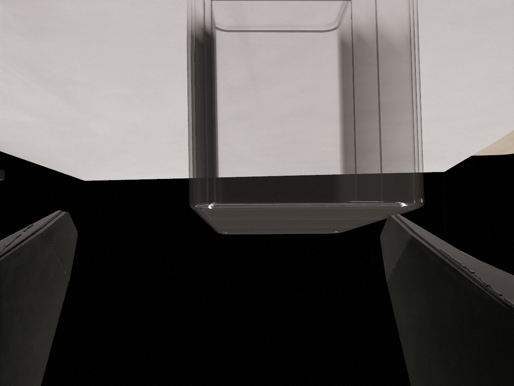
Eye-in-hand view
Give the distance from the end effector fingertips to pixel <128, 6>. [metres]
The gap is 0.141 m.
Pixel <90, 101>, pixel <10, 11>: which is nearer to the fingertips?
closer: pixel <10, 11>
